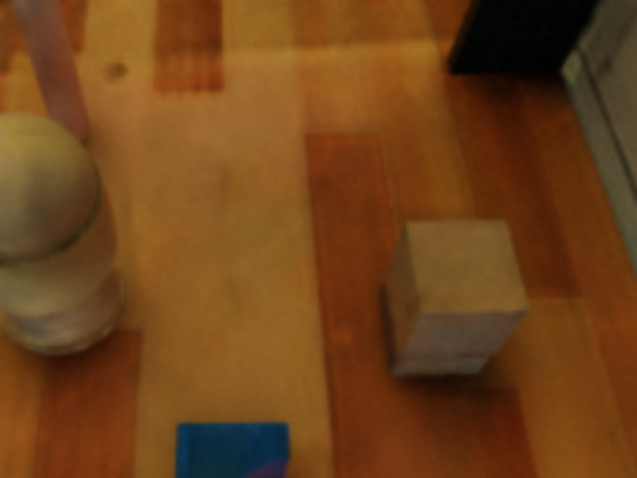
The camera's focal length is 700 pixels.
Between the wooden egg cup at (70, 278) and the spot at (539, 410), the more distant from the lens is the spot at (539, 410).
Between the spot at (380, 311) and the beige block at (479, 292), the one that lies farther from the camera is the spot at (380, 311).
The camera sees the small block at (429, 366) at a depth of 22.0 centimetres.
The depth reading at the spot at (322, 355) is 22.6 centimetres.
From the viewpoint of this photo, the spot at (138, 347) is 22.0 centimetres away.
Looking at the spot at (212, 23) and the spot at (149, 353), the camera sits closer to the spot at (149, 353).
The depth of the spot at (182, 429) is 17.7 centimetres.
